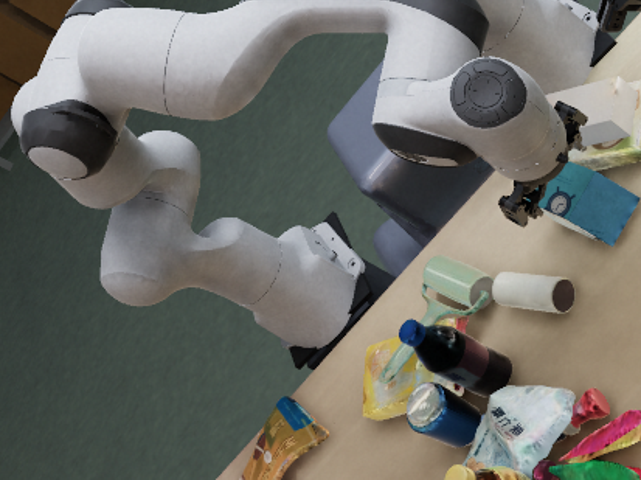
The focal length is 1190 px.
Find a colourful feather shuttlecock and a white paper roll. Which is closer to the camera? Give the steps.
Colourful feather shuttlecock: pixel (582, 452), depth ≈ 131.9 cm
White paper roll: pixel (522, 285), depth ≈ 147.6 cm
Depths: 131.9 < 147.6
Closer to the camera: colourful feather shuttlecock
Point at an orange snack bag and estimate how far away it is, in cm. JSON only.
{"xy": [270, 457], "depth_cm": 171.5}
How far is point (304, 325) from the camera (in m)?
1.753
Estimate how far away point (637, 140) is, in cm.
144.9
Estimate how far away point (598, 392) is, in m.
1.352
